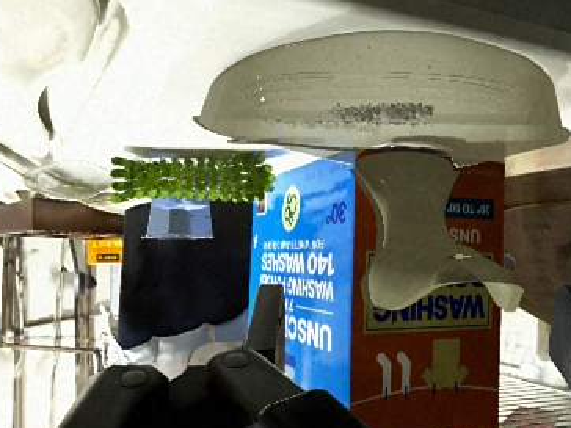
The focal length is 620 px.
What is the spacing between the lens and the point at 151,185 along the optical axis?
55.2 centimetres

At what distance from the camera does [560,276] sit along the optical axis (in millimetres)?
633

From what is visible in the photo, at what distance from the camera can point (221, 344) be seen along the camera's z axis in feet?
0.446

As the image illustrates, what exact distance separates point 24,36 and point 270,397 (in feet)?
1.031

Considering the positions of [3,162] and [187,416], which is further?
[3,162]

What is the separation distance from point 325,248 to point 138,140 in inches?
7.10

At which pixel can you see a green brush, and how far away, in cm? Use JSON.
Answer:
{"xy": [234, 176], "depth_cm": 55.5}

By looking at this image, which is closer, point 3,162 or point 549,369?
point 3,162

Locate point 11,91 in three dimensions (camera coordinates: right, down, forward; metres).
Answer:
(-0.200, -0.088, 0.486)

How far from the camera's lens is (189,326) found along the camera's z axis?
0.873 meters

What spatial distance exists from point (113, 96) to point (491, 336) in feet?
1.233

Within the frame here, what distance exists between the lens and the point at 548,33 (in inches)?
10.38

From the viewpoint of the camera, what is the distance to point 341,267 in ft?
1.718

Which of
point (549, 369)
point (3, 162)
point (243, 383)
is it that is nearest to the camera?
point (243, 383)

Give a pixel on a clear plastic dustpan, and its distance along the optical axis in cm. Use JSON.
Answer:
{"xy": [430, 91], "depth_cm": 24.0}

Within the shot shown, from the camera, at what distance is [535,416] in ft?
2.792

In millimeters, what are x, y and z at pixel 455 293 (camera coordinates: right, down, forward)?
(151, 71, 539)

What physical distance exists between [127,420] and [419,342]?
0.452 metres

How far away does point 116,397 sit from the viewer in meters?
0.108
